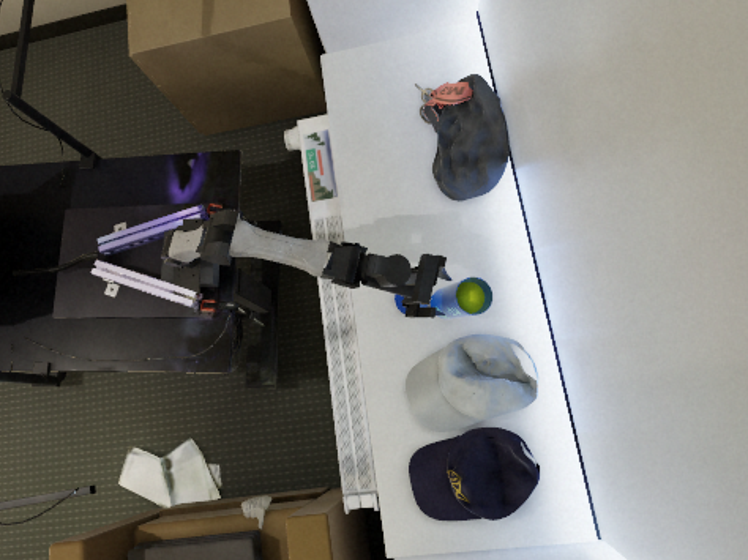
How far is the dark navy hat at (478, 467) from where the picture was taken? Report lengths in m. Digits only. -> 1.32
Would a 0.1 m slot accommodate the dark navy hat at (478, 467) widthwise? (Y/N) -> N.
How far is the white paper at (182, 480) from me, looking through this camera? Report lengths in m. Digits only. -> 2.27
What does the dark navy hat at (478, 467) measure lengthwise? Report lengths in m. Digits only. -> 0.27
